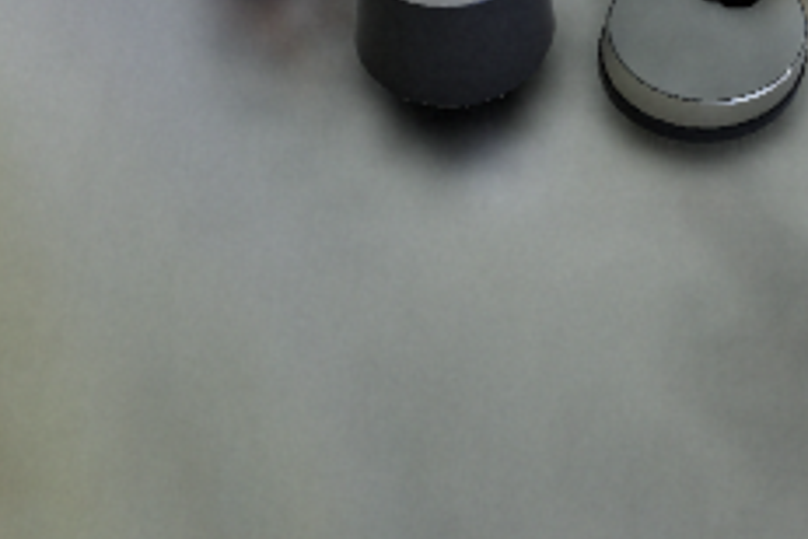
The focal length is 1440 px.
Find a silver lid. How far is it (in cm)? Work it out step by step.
Position in the image: (746, 47)
Endpoints: (598, 47), (807, 47)
Size in the image = 807 - 598 = 209 px
Actual size: about 5.7 cm
Depth = focal length * actual size / size in the image = 1440 * 5.7 / 209 = 39.3 cm
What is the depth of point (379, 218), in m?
0.41
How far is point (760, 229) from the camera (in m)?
0.39
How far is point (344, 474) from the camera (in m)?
0.38
